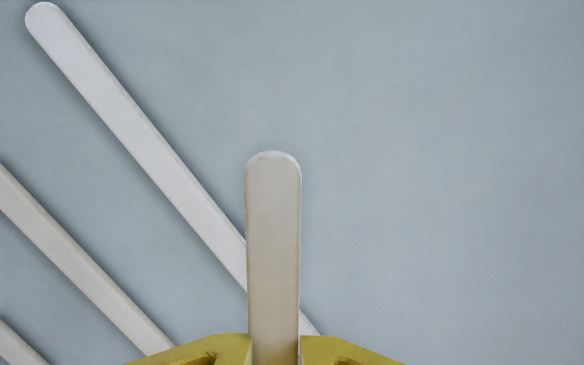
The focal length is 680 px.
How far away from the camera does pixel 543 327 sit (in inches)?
5.56

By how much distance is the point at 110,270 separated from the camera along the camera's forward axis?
0.136 metres

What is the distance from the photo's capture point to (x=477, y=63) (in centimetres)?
11.1

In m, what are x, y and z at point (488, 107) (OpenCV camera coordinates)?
(0.033, -0.013, 0.115)

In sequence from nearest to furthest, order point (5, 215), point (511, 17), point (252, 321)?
point (252, 321) → point (511, 17) → point (5, 215)

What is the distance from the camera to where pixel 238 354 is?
0.273 feet

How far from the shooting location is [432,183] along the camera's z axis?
0.124m

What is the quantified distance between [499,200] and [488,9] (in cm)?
3.6

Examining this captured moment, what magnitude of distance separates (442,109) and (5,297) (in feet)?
0.310

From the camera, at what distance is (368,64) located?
0.367 feet

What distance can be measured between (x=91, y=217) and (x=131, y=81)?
3.0cm

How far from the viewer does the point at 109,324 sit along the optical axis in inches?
5.64

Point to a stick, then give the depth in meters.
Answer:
(265, 179), 0.077 meters

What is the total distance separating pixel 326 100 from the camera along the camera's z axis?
11.5 centimetres

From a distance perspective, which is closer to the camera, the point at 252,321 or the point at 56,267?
the point at 252,321

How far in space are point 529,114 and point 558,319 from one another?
0.159 feet

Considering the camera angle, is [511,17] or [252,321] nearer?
[252,321]

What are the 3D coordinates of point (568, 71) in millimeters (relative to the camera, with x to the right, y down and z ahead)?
(45, -18, 112)
